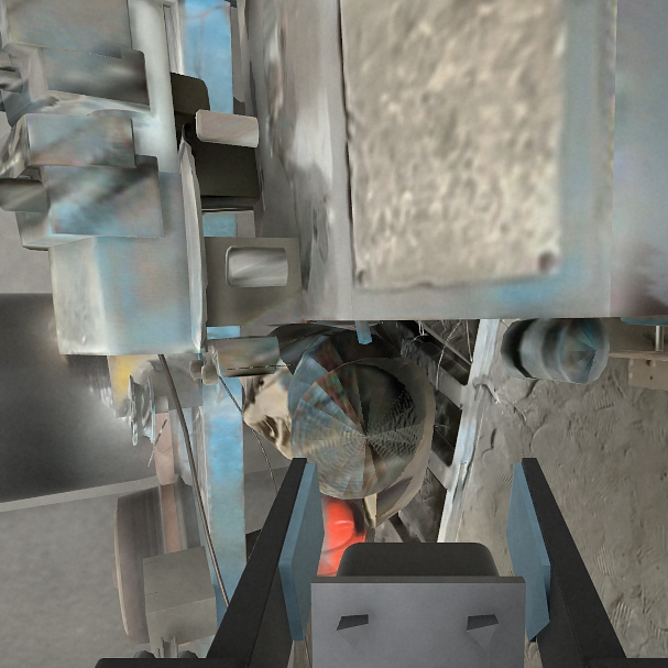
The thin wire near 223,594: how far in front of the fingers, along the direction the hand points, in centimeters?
Still 22.4 cm.
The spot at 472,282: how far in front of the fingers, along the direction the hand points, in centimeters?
Still 7.2 cm.
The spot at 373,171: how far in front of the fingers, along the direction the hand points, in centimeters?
Still 11.6 cm.
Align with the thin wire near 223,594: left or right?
I'd say left.
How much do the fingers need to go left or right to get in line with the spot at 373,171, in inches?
That's 0.7 in left.
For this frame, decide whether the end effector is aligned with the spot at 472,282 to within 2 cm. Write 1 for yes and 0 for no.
0
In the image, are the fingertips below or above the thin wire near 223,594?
The fingertips appear above the thin wire near 223,594 in the image.
